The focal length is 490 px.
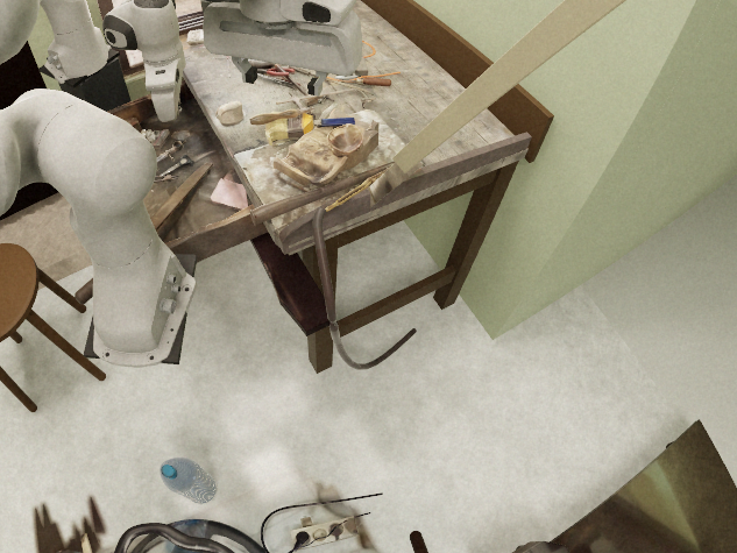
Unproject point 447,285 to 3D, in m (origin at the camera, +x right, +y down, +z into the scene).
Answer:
(0.251, 0.030, 1.547)

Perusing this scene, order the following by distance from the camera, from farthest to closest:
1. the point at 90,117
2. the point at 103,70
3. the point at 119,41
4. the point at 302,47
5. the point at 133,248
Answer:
1. the point at 103,70
2. the point at 119,41
3. the point at 133,248
4. the point at 302,47
5. the point at 90,117

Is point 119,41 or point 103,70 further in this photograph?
point 103,70

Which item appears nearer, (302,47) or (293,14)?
(293,14)

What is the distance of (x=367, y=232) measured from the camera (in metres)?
1.003

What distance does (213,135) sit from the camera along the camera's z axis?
1147mm

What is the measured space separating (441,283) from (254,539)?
0.932 meters

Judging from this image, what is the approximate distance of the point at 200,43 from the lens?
118.7 centimetres

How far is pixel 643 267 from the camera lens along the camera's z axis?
6.021ft

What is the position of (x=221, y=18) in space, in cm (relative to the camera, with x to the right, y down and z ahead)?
(-17.2, -30.7, 51.2)

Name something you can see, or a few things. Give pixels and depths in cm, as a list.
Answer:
- translucent plastic bottle (195, 474): 106.8 cm

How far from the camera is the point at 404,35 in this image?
127.0 centimetres

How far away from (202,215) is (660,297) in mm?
1732

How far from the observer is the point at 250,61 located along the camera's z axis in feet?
3.673

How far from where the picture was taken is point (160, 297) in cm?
71.1

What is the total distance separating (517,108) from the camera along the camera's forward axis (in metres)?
1.029

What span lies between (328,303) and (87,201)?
469 millimetres

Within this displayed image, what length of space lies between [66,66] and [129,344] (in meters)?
0.869
